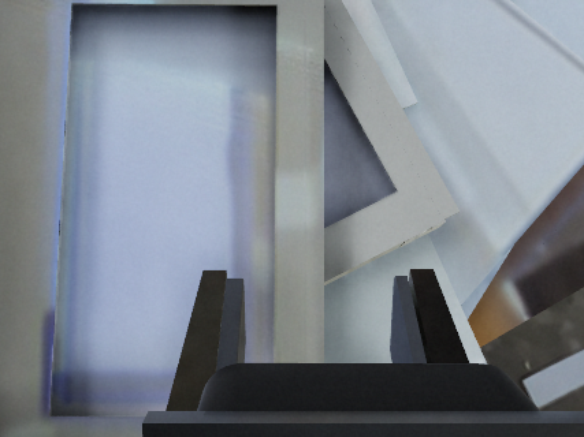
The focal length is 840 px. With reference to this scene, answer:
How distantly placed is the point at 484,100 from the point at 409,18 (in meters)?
0.033

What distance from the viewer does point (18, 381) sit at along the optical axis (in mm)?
202

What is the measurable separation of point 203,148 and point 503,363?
1.043 meters

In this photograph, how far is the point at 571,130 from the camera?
24.7cm

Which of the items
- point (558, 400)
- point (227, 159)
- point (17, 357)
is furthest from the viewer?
point (558, 400)

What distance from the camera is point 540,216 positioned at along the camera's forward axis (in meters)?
0.247

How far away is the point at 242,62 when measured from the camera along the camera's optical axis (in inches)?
9.04

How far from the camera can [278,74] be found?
216mm

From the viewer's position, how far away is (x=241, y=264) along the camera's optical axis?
22.0 centimetres

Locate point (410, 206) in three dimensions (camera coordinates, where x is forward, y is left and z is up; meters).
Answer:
(0.225, -0.032, 0.003)

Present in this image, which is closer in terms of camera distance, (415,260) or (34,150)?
(34,150)

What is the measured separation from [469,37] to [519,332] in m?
1.009

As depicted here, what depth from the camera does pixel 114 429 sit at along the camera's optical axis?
0.200 metres

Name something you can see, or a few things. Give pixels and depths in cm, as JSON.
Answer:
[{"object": "white card strip", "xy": [583, 372], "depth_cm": 118.8}]

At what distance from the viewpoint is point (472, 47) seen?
25.1 centimetres

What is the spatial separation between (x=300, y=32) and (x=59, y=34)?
0.062 m

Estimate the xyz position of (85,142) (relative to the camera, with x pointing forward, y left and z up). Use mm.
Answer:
(225, 55, 20)

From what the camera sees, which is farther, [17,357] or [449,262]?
[449,262]
